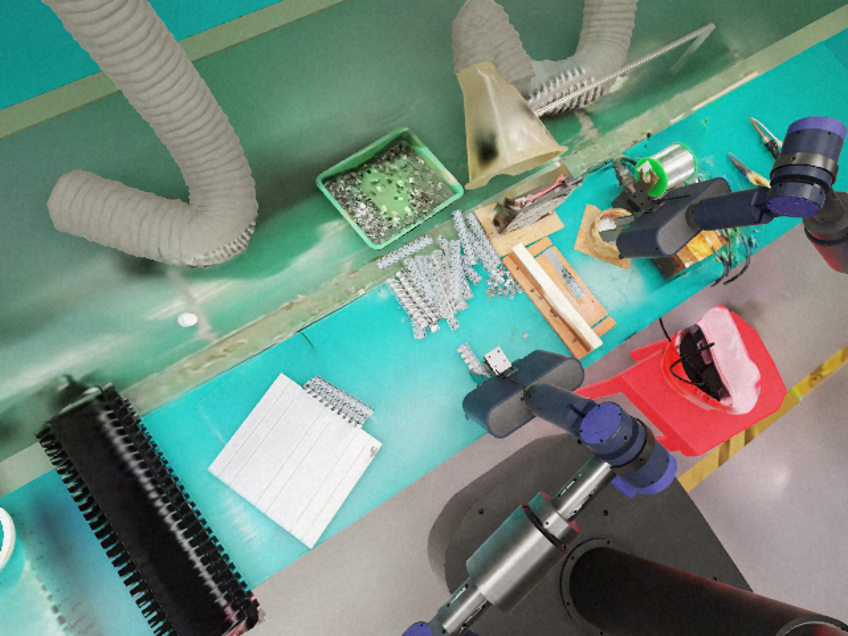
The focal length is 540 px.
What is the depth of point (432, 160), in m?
0.986
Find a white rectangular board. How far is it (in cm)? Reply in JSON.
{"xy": [302, 449], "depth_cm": 83.3}
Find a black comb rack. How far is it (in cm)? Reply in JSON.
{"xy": [149, 506], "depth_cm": 75.7}
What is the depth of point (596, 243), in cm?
98.2
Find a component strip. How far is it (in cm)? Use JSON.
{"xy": [547, 253], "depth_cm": 97.2}
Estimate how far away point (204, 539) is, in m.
0.752
